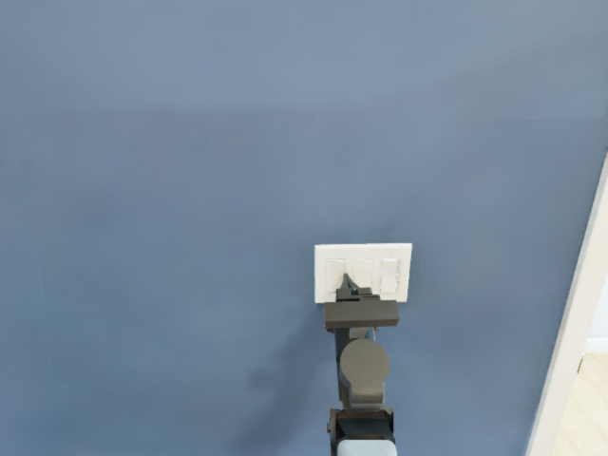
A string stretched from the switch paddle near x=390, y=276 to the spot at x=350, y=260 would measure 7.7 centimetres.
The 3D distance between the spot at x=399, y=290 and the spot at x=362, y=423 comes to 25.8 centimetres.
Of the spot at x=366, y=439 and the spot at x=320, y=257, the more distant from the viewpoint is the spot at x=320, y=257.
The segment joining the spot at x=366, y=439 and the wall light switch near x=380, y=252 has a length of 29.1 centimetres.
The z-distance from the camera to the switch paddle near x=390, y=276 is 68.0 centimetres.
The camera depth at the wall light switch near x=380, y=252 is 66.4 centimetres.
In camera coordinates, the spot at x=369, y=288 has a depth of 55.5 centimetres.
